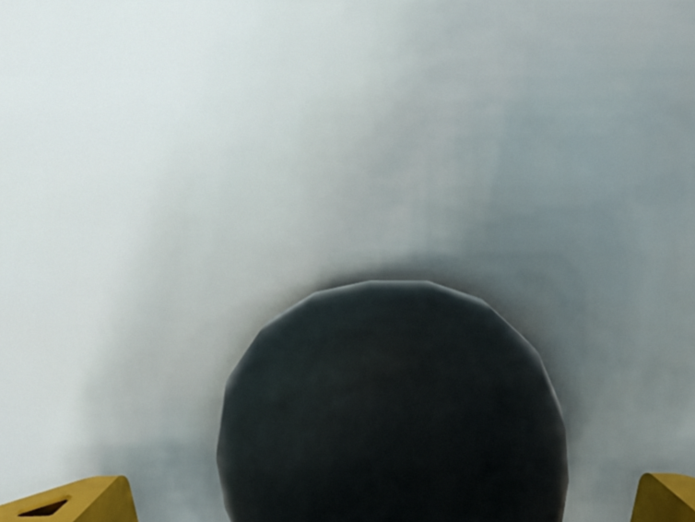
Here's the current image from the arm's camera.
### How far is point (660, 356) from where the picture was taken?
Around 0.094 meters

### how far apart point (682, 26) and point (382, 130)
Around 0.040 meters

### From where this photo was taken, how far away is point (329, 286)?
Around 0.090 meters

### Is the separation between point (682, 26) and the camera under 0.1 meters? True or false?
True

### Please tell me the depth of point (273, 132) as seen from the camera.
Around 0.080 meters

### Can you tell how far point (382, 130) is from the camera?
Around 0.080 meters

### Find the depth of point (549, 148).
Around 0.080 meters

### Is it more than 0.057 meters from the camera to point (404, 140)? True or false?
True

